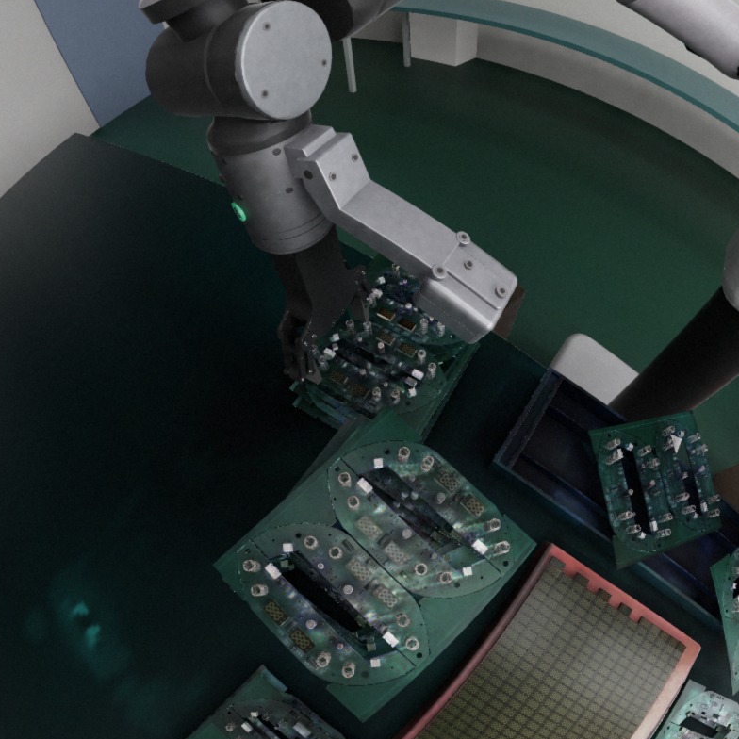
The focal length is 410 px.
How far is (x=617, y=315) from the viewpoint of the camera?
4.784 ft

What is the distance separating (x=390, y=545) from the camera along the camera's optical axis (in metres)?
0.281

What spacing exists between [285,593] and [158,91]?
0.331 m

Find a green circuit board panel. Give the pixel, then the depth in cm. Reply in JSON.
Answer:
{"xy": [380, 399], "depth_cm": 42.7}

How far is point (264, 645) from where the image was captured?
38.5 centimetres

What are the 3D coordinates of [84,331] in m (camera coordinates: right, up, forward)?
(-0.542, 0.088, 0.641)

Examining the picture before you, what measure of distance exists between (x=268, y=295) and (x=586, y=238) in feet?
5.472

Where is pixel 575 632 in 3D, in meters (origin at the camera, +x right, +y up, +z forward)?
(0.238, -0.288, 0.345)

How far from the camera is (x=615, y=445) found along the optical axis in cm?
41.4

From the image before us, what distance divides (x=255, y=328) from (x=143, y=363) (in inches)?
7.85

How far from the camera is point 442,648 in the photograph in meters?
0.245

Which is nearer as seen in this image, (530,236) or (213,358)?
(213,358)

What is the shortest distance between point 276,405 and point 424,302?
1.213 ft

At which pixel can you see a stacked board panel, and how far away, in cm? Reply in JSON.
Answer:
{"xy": [388, 539], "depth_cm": 28.7}

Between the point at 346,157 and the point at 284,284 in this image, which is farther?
the point at 284,284

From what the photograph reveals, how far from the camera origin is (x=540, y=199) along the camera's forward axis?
181.6cm

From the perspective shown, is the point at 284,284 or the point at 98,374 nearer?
the point at 284,284

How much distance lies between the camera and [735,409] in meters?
1.221

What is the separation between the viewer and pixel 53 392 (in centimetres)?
58.1
